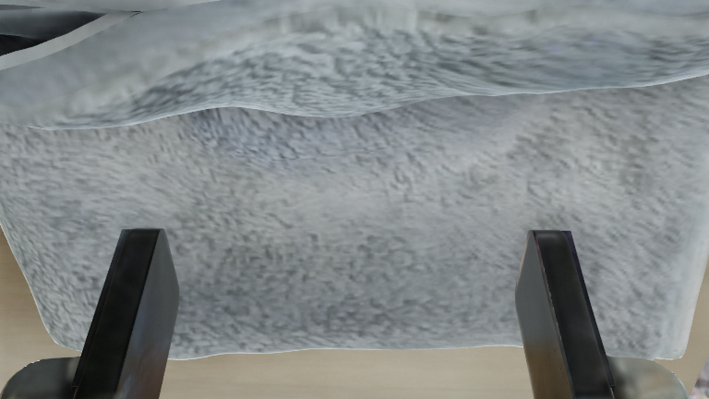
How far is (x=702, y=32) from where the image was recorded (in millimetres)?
106

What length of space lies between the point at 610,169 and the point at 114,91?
10.3 centimetres

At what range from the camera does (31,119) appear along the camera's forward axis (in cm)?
10.9

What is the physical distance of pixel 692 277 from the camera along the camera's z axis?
170mm

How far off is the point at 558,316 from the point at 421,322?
7.0cm

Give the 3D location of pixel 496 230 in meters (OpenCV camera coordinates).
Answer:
(0.033, 0.007, 0.170)

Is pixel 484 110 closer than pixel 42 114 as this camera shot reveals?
No

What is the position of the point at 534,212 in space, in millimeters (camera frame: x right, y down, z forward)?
(41, 3, 166)

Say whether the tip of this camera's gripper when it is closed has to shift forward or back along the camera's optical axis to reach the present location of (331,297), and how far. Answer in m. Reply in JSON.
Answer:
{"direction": "forward", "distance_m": 0.036}

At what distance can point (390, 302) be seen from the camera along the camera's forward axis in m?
0.18

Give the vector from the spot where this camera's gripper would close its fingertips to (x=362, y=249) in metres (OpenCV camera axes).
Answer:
(0.003, 0.005, 0.028)

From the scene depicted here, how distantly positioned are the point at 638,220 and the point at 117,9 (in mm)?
119

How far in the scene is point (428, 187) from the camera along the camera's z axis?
162 millimetres

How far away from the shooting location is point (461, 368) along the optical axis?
9.31 inches

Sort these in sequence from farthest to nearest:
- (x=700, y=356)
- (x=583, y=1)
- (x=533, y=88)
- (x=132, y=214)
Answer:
(x=700, y=356) > (x=132, y=214) > (x=533, y=88) > (x=583, y=1)

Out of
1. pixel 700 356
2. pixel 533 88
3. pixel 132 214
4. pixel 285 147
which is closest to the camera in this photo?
pixel 533 88

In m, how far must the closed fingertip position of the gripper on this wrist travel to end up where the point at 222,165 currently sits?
0.03

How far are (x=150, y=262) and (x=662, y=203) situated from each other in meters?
0.11

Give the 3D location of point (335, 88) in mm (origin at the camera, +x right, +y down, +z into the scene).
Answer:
(-3, -19, 124)

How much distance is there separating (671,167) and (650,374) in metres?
0.06

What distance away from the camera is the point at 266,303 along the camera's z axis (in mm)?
183

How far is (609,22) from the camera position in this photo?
0.349 feet

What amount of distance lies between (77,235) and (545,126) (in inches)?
4.33

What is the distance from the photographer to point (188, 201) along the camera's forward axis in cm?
16.8

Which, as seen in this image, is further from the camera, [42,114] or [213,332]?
[213,332]

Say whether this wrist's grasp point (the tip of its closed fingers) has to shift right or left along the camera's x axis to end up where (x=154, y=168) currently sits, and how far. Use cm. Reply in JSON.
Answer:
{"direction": "left", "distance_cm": 4.3}

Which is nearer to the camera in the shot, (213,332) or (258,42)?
(258,42)
